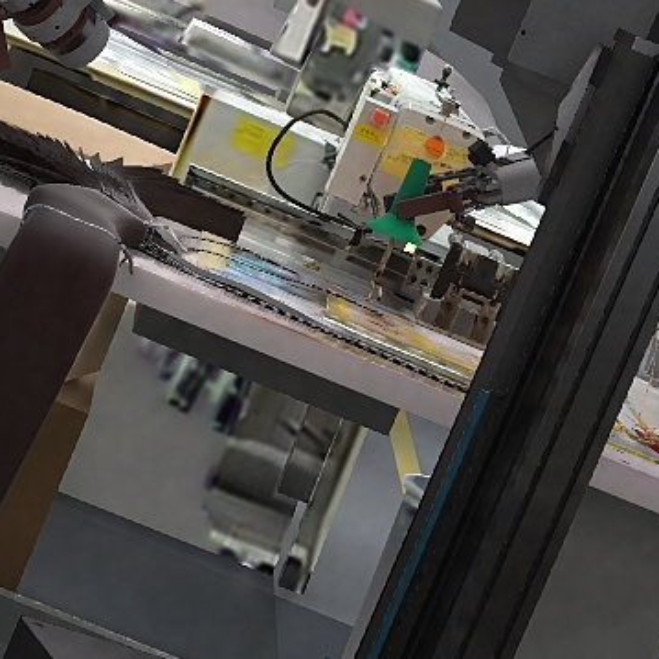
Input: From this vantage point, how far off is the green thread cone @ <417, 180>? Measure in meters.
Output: 4.16 m
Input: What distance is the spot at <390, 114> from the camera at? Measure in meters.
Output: 4.35 m
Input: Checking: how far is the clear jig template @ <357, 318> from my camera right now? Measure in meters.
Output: 4.28 m
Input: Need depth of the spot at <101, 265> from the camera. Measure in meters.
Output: 3.86 m
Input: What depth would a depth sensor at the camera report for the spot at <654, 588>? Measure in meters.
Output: 4.54 m
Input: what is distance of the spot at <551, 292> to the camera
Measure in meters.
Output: 3.70 m
